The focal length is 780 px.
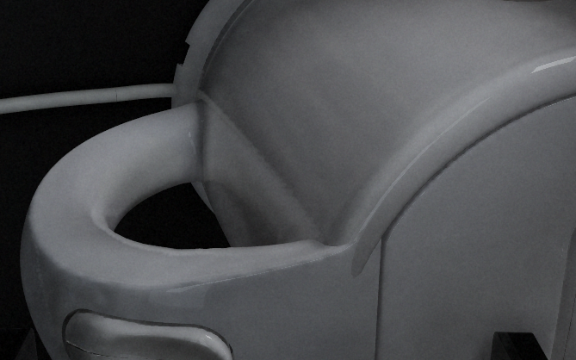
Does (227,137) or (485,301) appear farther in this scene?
(227,137)

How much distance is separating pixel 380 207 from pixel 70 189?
9.3 centimetres

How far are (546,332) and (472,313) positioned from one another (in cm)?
1.8

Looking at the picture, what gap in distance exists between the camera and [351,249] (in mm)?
149

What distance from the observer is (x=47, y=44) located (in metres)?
0.29

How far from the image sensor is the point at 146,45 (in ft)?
0.98

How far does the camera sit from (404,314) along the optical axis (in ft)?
0.51

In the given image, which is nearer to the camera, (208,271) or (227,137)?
(208,271)

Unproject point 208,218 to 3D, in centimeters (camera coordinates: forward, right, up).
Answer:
(33.3, -3.4, -1.6)

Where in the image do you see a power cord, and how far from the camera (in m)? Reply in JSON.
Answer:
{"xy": [80, 100], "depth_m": 0.290}

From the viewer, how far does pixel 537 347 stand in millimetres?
141

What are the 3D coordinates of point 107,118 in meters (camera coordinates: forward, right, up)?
(0.306, -0.071, 0.024)

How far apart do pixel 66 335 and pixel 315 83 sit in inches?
3.20

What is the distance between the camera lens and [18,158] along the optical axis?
0.30 m

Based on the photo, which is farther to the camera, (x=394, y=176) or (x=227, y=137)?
(x=227, y=137)

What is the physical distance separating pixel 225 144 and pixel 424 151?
0.10 m

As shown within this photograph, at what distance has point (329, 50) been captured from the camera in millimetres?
196

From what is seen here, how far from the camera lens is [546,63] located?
14.7 cm
